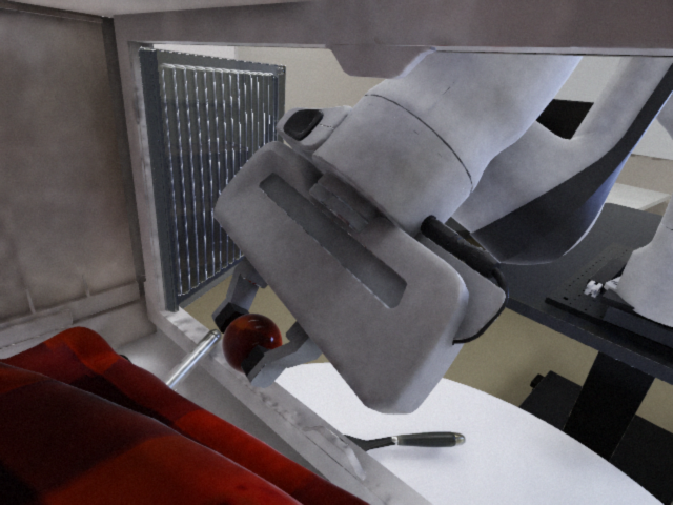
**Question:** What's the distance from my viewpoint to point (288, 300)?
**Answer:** About 8.6 in.

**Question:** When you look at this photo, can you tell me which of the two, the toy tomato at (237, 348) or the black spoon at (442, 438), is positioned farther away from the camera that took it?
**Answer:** The black spoon.

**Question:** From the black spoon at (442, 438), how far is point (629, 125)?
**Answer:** About 18.7 in.

